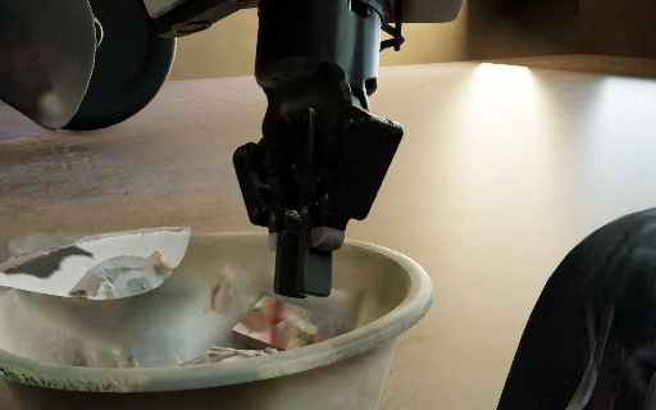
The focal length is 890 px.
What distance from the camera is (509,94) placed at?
7.506 feet

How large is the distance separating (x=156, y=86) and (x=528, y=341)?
1.673 meters

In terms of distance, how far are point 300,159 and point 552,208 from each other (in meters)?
0.622

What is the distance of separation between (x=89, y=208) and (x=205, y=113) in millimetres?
991

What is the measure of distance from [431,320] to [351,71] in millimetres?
269

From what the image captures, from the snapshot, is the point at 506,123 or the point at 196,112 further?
the point at 196,112

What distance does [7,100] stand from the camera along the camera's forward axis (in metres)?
1.646

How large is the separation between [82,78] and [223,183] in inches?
22.24

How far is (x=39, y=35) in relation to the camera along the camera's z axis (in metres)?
1.635

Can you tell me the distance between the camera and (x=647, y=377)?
0.295 meters

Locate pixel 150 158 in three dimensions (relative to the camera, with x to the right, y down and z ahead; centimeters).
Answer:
(-30.4, -8.0, 152.2)

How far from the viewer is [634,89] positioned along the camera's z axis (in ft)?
7.537

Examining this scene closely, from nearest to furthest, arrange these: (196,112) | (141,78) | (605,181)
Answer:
(605,181)
(141,78)
(196,112)

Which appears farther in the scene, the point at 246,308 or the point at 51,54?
the point at 51,54

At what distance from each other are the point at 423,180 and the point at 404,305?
806 mm

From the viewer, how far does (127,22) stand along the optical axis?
187.3cm

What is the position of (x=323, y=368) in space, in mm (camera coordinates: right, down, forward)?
(-2, 78, 426)

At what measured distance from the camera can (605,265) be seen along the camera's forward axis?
0.315m

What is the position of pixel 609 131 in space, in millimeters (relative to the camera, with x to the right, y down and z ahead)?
(514, -135, 1626)

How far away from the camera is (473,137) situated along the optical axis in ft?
5.286

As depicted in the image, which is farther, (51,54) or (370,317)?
(51,54)

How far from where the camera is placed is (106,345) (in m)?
0.601

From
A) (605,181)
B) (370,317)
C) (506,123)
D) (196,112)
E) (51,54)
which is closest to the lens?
(370,317)
